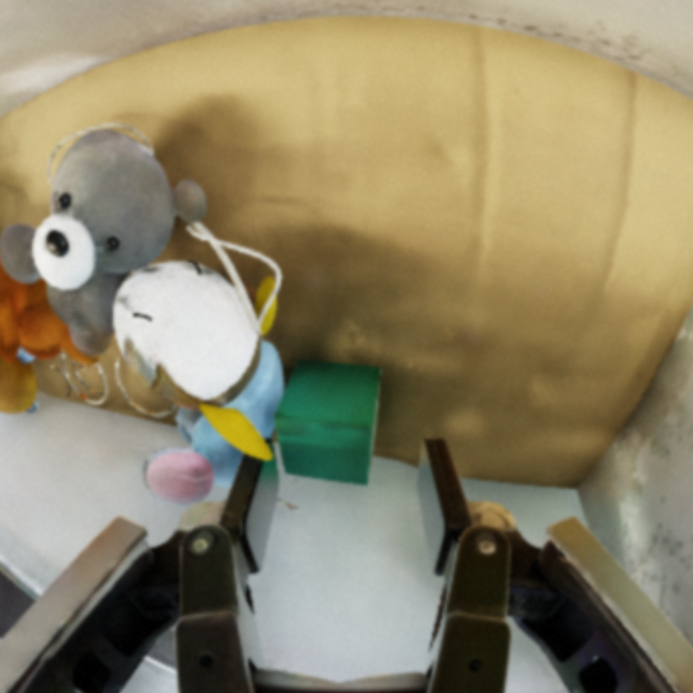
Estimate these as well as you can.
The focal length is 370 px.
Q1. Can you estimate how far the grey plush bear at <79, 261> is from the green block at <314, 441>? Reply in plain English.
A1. 8.2 cm

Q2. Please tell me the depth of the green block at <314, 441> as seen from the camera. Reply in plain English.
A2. Roughly 10.9 cm from the viewpoint.

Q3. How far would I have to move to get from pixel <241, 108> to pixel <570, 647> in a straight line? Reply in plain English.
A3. I'd say 15.9 cm.

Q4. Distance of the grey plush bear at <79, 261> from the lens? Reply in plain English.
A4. Somewhere near 7.0 cm.

